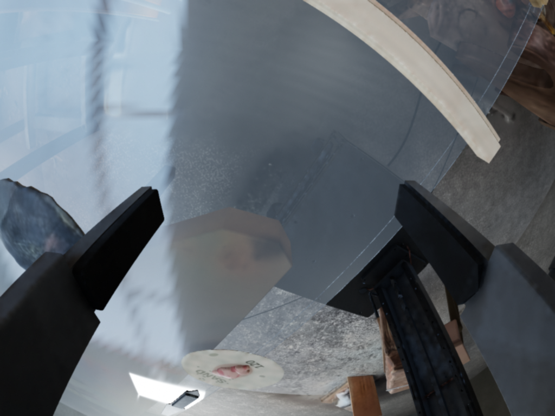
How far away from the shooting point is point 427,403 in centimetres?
42.7

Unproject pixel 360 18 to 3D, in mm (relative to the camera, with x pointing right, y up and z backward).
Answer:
(28, 64, -68)

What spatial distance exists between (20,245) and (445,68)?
25.8 cm

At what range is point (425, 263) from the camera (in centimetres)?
78.2

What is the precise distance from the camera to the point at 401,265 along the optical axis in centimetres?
72.2

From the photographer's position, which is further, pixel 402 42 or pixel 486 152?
pixel 486 152

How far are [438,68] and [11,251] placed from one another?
282 mm

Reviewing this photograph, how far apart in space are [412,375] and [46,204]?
74.4cm

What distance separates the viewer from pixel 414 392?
45.5 cm

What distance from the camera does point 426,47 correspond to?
0.074 m

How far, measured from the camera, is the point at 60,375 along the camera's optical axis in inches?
1.23

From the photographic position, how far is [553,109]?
0.305 metres

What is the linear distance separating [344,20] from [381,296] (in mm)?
808

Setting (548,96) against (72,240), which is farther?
(548,96)

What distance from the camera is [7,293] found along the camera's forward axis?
2.7cm

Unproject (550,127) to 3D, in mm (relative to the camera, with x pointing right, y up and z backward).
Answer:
(823, 244, -438)

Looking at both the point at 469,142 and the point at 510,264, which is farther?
the point at 469,142
